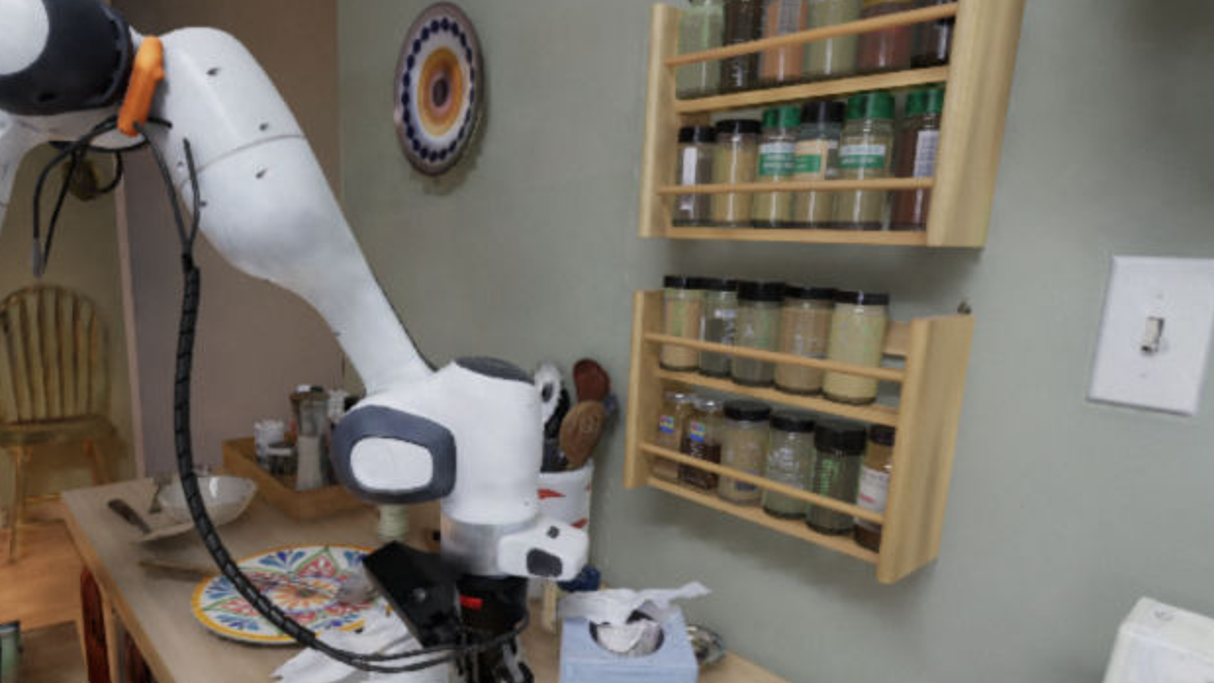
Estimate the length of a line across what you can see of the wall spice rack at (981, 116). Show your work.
Actual size ~ 33.3 cm
Opposite edges: (648, 72), (1012, 84)
Size in pixels = sqrt((1012 - 648)**2 + (84 - 72)**2) = 364 px
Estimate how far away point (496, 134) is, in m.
1.146
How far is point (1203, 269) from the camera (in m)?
0.544
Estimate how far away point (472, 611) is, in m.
0.651
